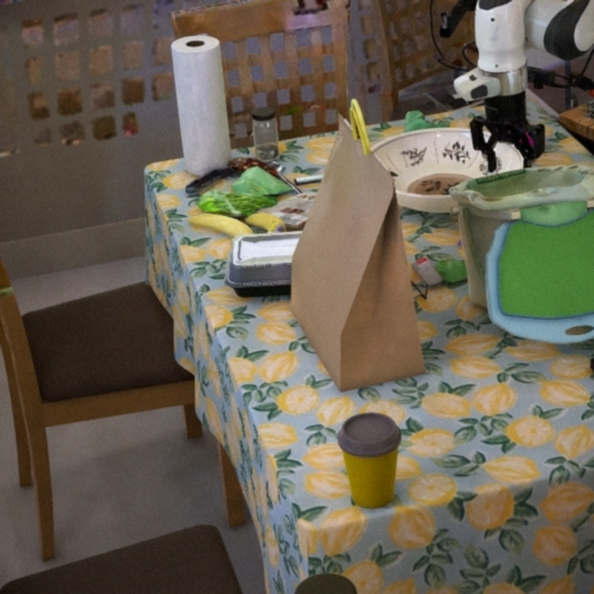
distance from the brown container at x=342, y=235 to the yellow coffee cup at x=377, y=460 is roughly 0.49m
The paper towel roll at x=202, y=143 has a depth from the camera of 3.42m.
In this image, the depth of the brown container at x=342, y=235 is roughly 2.71m.
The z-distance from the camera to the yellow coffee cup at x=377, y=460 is 2.36m.
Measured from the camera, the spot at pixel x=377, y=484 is 2.39m away.
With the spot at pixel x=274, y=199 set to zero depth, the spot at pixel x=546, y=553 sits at -0.80m.
